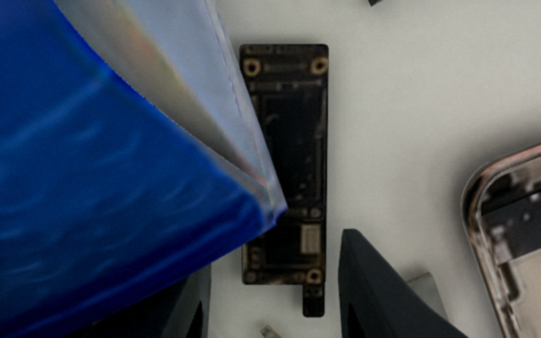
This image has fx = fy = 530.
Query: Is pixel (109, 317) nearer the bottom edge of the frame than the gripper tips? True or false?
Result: true
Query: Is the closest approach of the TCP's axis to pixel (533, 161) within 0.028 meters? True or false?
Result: false
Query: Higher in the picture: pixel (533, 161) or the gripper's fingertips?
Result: pixel (533, 161)
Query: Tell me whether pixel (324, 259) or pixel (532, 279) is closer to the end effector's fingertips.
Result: pixel (324, 259)
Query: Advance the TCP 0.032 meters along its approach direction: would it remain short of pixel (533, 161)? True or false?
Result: false
